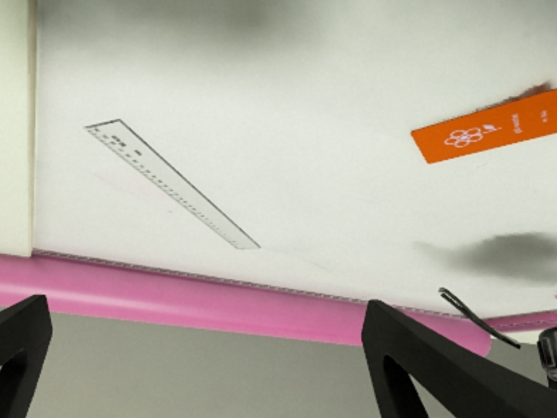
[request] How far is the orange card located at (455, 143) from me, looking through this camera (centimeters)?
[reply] 32
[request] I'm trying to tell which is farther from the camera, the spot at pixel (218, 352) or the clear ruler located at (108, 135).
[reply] spot at pixel (218, 352)
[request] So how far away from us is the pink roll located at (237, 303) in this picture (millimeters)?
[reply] 694
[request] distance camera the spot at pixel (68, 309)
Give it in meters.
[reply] 0.57
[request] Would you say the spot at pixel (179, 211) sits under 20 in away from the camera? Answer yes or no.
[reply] yes
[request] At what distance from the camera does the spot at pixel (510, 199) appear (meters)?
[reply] 0.42
